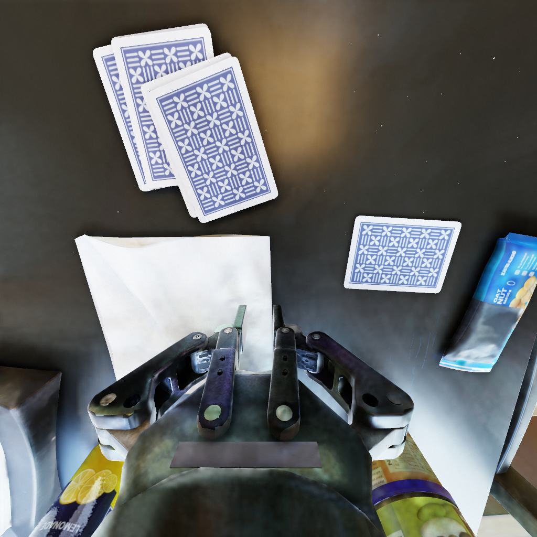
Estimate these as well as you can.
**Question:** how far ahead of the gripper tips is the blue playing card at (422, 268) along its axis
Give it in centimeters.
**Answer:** 1.3 centimeters

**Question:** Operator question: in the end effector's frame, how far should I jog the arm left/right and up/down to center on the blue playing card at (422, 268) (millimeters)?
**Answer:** Right by 141 millimeters, up by 38 millimeters

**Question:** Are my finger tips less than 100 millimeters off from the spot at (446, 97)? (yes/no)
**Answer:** No

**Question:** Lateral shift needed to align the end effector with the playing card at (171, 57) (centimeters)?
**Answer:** Left by 5.5 centimeters

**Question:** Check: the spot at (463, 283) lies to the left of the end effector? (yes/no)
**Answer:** No

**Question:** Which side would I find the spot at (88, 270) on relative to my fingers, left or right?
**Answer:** Left

